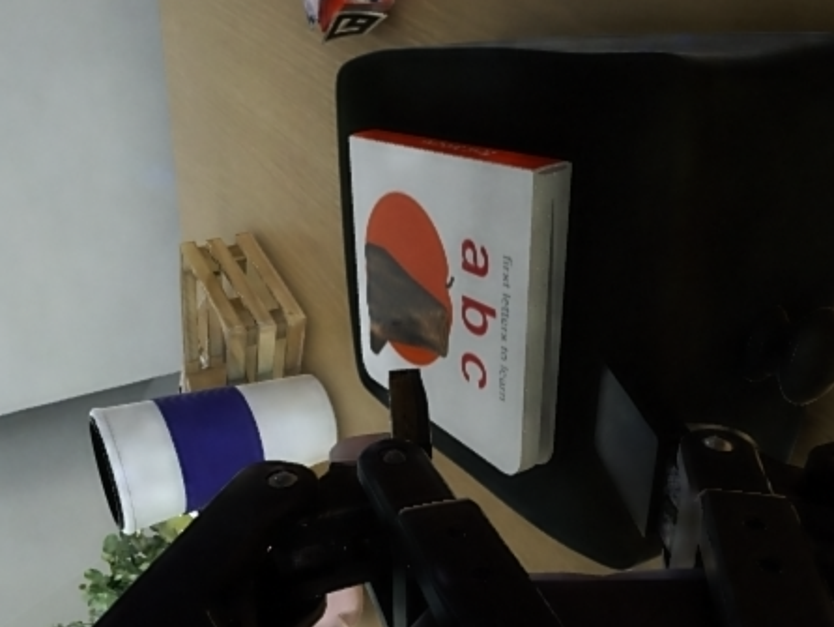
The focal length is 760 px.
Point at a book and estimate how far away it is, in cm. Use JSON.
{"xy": [466, 255], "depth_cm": 22.0}
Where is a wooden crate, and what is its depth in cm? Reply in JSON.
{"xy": [251, 319], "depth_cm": 54.7}
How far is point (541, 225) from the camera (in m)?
0.193
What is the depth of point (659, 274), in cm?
17.5
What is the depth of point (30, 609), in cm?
79.4
